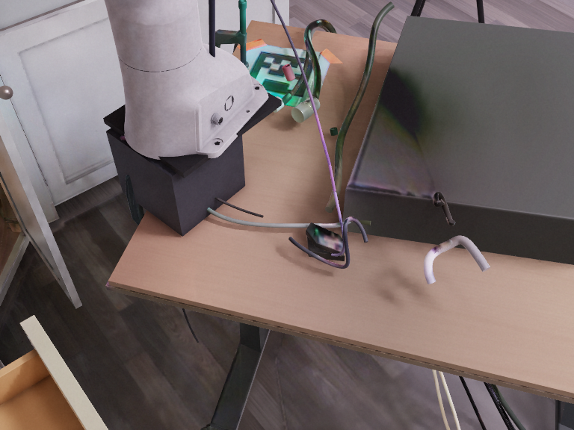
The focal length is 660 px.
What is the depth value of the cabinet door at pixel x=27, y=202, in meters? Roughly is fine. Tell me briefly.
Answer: I'd estimate 1.4 metres.
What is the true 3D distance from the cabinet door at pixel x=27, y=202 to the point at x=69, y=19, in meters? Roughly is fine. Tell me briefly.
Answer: Close to 0.5 metres.
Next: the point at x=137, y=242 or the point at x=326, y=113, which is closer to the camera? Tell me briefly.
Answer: The point at x=137, y=242, it seems.
